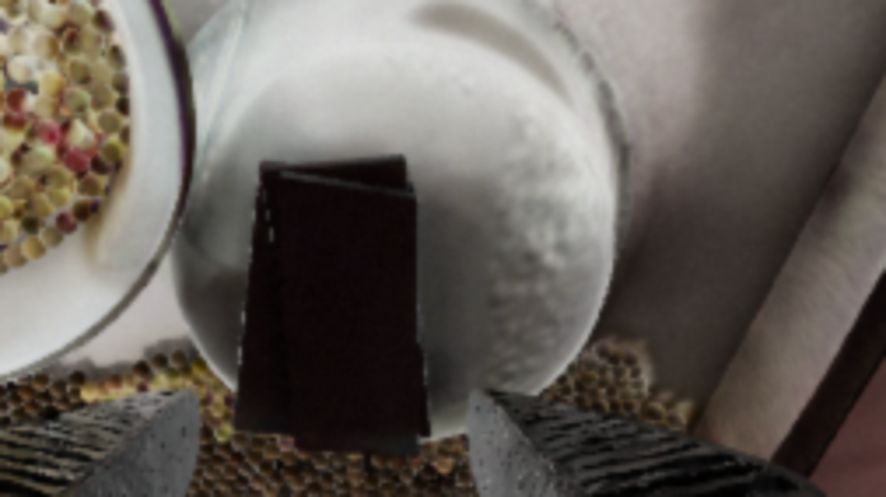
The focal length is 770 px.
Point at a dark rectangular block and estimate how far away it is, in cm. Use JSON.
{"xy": [351, 397], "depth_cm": 13.7}
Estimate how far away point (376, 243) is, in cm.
12.3
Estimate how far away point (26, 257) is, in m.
0.15
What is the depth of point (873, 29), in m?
0.15
